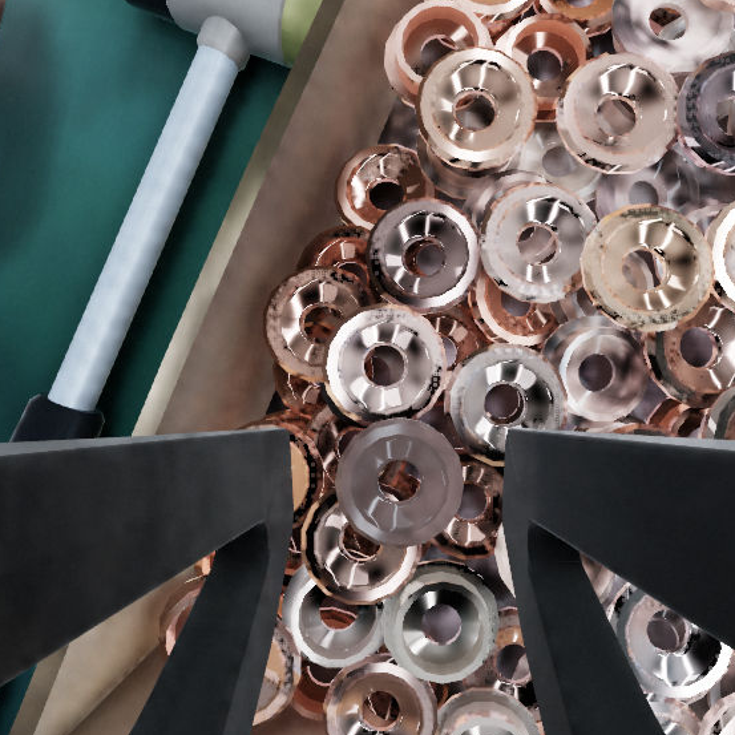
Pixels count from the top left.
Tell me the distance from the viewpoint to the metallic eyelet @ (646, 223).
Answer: 88 millimeters
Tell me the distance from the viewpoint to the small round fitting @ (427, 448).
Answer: 93 millimeters
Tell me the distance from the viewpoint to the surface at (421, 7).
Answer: 101 millimeters
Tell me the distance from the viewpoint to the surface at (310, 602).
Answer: 106 millimeters
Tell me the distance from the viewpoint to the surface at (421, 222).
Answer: 100 millimeters
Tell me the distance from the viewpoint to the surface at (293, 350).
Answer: 101 millimeters
